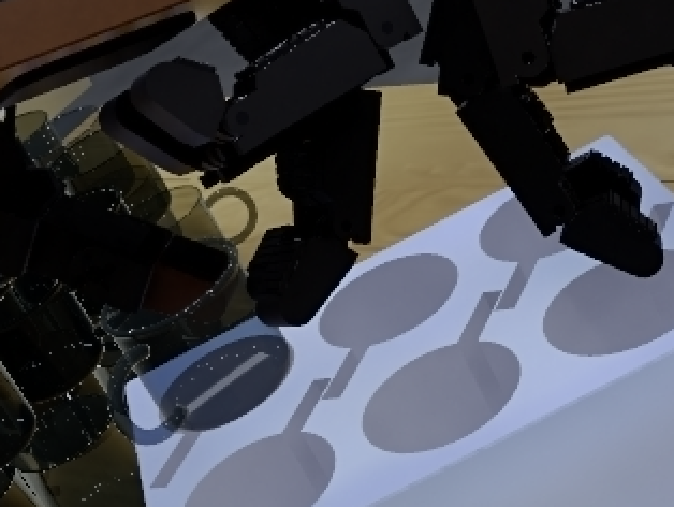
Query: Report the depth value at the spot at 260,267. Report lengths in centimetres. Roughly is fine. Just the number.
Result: 55
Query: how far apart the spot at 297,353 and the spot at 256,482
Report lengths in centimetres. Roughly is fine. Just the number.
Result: 5
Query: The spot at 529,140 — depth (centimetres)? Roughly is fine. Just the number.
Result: 52
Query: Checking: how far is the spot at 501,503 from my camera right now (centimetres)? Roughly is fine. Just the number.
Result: 50
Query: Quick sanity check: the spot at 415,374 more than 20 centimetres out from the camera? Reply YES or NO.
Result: YES
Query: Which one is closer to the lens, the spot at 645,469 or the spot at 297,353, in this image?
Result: spot at 645,469
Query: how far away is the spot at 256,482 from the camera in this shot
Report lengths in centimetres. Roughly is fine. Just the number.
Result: 56
